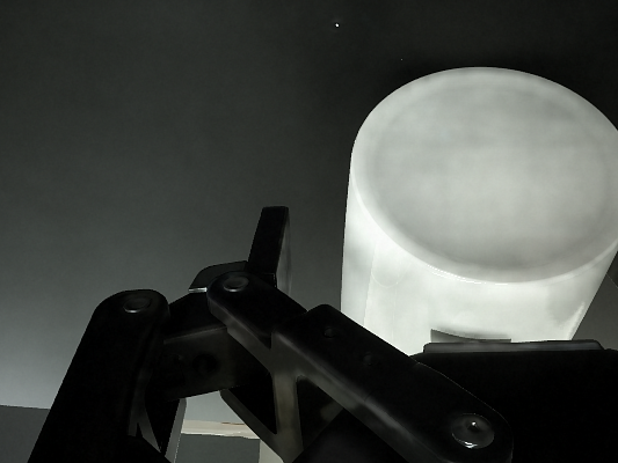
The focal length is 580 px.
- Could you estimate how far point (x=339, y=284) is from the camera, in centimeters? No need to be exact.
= 30
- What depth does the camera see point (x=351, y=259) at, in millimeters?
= 165
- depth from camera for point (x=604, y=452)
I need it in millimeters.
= 77
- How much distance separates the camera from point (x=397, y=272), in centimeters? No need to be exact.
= 14
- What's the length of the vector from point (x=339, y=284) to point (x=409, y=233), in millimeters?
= 165
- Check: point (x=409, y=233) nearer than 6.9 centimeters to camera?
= no
